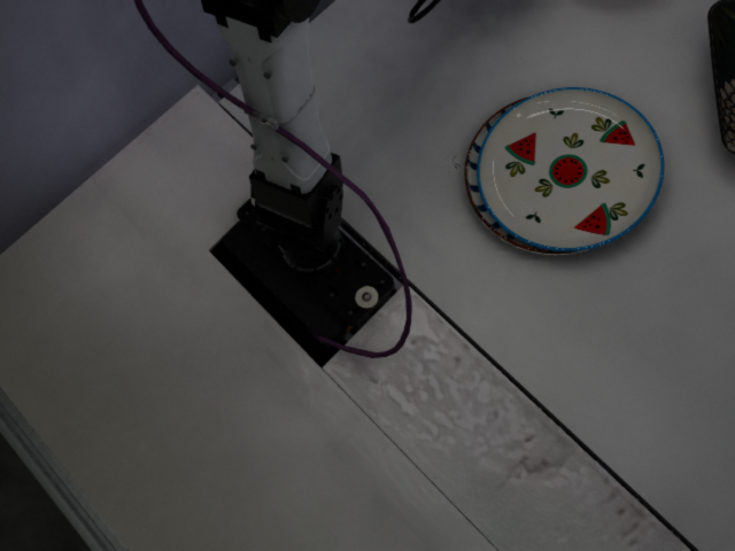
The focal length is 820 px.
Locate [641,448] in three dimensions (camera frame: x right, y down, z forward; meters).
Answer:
(0.273, 0.172, 0.806)

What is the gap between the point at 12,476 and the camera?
1.709 metres

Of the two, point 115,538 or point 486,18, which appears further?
point 486,18

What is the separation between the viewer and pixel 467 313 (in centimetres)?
88.4

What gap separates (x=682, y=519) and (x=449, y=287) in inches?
12.99

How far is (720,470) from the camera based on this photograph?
2.581 ft

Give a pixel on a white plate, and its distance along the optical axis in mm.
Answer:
(594,165), 899 mm

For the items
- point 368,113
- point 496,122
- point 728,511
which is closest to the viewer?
point 728,511

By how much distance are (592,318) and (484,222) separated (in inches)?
6.14

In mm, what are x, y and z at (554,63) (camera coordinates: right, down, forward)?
(225, -255, 977)

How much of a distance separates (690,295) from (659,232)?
3.06 inches

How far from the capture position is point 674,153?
2.991 feet

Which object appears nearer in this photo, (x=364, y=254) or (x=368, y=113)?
(x=364, y=254)

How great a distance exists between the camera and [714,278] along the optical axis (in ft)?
2.802

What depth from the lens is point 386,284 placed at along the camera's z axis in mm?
882

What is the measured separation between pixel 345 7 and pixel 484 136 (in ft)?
0.888

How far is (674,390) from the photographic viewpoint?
82.0 centimetres

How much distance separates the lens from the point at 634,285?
0.865m
